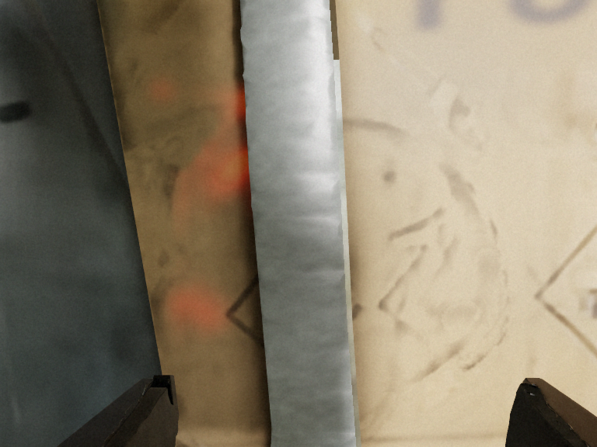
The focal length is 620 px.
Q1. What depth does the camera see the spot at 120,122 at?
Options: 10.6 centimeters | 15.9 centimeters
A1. 15.9 centimeters

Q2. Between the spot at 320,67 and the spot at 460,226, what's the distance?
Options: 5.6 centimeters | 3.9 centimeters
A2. 5.6 centimeters

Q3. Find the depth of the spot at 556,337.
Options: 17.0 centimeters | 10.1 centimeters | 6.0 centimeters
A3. 17.0 centimeters

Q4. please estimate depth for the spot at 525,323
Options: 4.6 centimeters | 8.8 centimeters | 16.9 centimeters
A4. 16.9 centimeters

